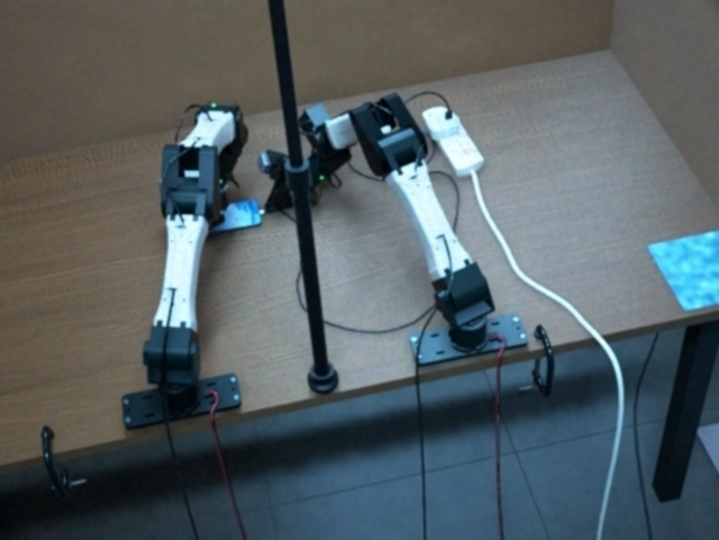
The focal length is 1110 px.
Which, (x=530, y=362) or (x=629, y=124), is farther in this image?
(x=530, y=362)

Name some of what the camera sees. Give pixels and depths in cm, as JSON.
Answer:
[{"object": "blue leaflet", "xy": [700, 264], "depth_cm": 206.1}, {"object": "white charger plug adapter", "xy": [445, 129], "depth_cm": 230.8}, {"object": "white power strip", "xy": [463, 162], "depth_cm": 226.8}]

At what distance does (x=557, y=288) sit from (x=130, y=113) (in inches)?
39.56

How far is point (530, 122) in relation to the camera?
238.7 cm

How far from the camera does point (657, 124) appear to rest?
2.354 m

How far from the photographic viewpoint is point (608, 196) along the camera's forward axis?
2.210m

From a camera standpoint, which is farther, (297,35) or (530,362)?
(530,362)

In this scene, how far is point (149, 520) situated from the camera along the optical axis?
2.613m

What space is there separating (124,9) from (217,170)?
0.546 m

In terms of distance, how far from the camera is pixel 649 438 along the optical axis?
2683 mm

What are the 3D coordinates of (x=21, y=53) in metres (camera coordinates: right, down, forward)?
(-0.688, -0.441, 2.252)

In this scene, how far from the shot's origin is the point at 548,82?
97.61 inches

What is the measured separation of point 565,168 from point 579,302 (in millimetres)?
370

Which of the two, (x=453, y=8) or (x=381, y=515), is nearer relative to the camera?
(x=453, y=8)

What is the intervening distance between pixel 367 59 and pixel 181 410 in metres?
0.959

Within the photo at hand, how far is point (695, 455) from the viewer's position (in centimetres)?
264.2

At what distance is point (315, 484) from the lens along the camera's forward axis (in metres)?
2.653

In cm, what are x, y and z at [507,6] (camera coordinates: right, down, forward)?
(32.0, -57.1, 241.2)
